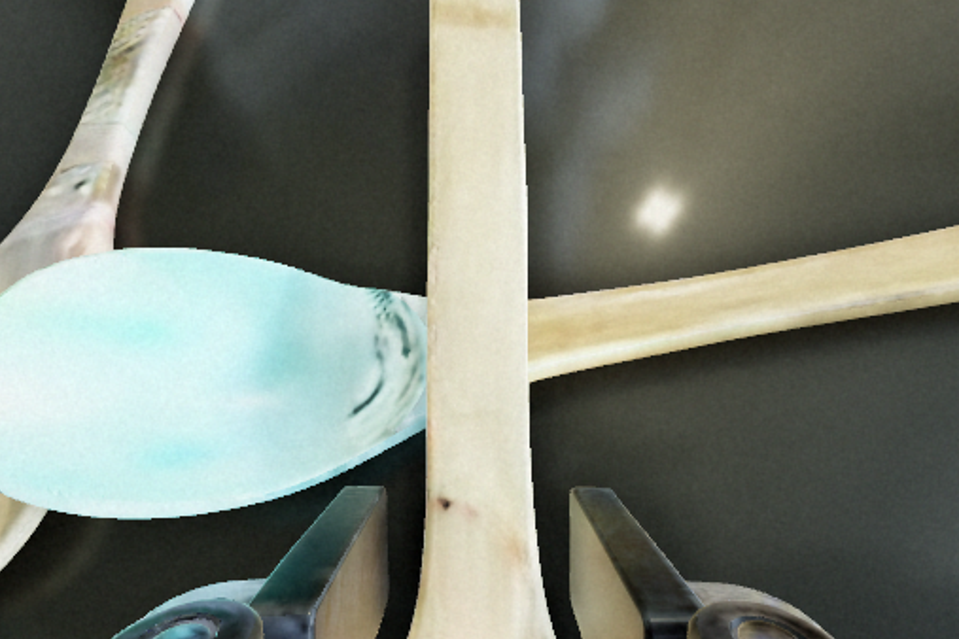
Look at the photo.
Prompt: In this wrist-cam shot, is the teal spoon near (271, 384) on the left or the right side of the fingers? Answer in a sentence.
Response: Horizontally, the teal spoon near (271, 384) is offset from the gripper to the left.

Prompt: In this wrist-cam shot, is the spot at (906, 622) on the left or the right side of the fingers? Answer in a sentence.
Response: Horizontally, the spot at (906, 622) is offset from the gripper to the right.

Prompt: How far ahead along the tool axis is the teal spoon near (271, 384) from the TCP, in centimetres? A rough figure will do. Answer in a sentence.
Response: Depth-wise, along the approach, the teal spoon near (271, 384) lies in front of the fingers by 3 cm.

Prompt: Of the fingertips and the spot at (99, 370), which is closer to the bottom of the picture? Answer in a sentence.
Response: The fingertips are closer to the bottom edge than the spot at (99, 370).

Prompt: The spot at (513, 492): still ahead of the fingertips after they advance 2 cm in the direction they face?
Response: Nope.

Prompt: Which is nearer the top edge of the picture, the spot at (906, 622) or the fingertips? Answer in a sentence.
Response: The fingertips are closer to the top edge than the spot at (906, 622).

